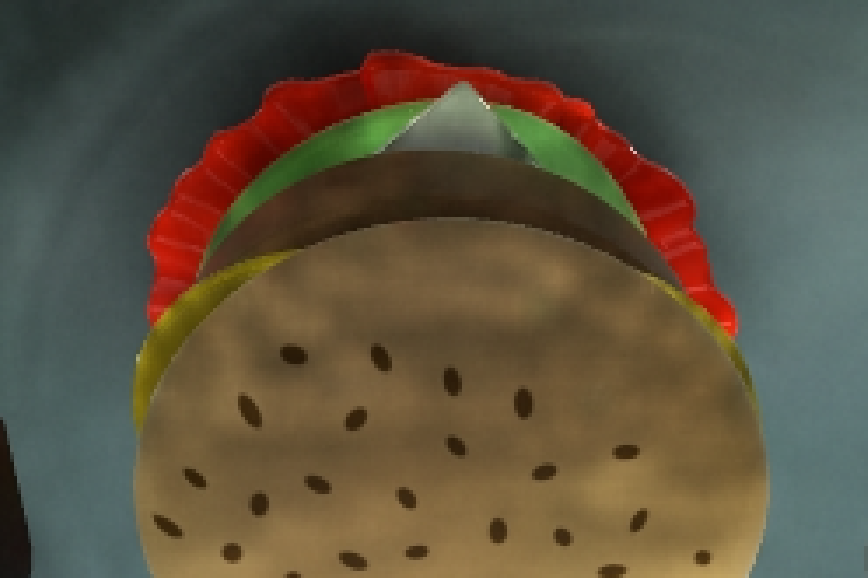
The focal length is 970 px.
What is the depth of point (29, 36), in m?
0.133
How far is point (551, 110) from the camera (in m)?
0.119
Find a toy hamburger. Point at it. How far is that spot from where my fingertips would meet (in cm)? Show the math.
Where the fingertips would meet: pixel (440, 401), depth ≈ 10.8 cm
Toy hamburger: pixel (386, 327), depth ≈ 8.7 cm
Forward = object depth - fingertip depth = 8.7 - 10.8 = -2.1 cm
Right of the fingertips ≈ -0.6 cm
Down from the fingertips ≈ -1.1 cm
Total distance = sqrt(forward^2 + right^2 + down^2) = sqrt((-2.1)^2 + (-0.6)^2 + (-1.1)^2) = 2.4 cm
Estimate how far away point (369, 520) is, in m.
0.088
